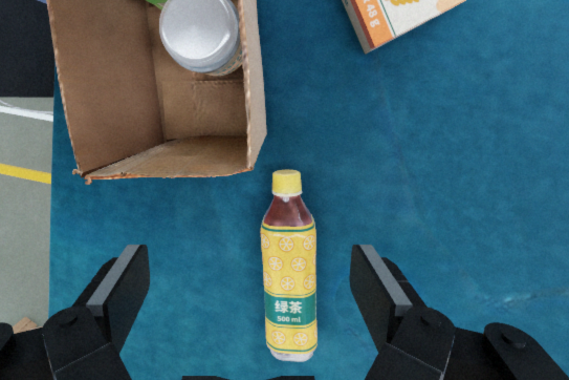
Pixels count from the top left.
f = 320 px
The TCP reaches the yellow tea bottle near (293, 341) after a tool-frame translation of 1.8 inches right, 7.9 inches down and 6.0 inches forward.
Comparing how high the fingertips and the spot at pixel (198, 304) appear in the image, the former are higher.
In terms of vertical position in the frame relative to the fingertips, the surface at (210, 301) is further down.
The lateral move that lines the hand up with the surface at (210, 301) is 2.1 inches left.
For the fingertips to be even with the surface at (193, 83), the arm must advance 9.6 inches.
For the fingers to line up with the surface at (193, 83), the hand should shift 2.6 inches left.
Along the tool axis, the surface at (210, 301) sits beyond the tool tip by 8.8 inches.
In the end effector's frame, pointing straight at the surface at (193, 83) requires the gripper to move up.
